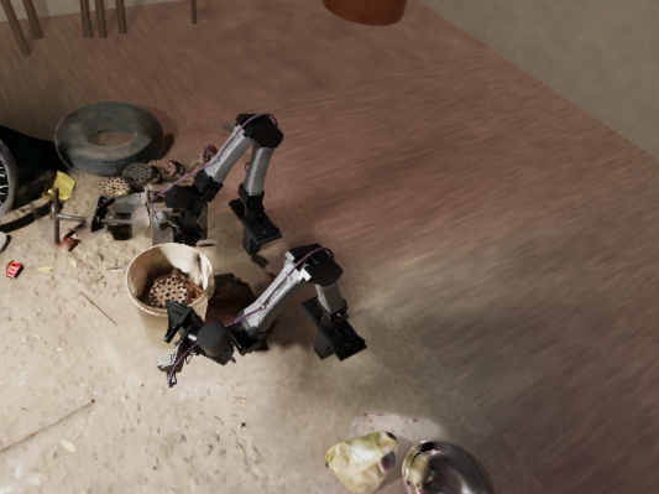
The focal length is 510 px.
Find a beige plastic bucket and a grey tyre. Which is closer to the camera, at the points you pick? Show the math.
Beige plastic bucket: pixel (153, 322), depth ≈ 150.6 cm
Grey tyre: pixel (147, 138), depth ≈ 213.2 cm
Depths: 150.6 < 213.2
Answer: beige plastic bucket
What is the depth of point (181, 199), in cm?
156.1
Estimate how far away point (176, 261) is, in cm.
164.7
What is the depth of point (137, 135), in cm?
214.2
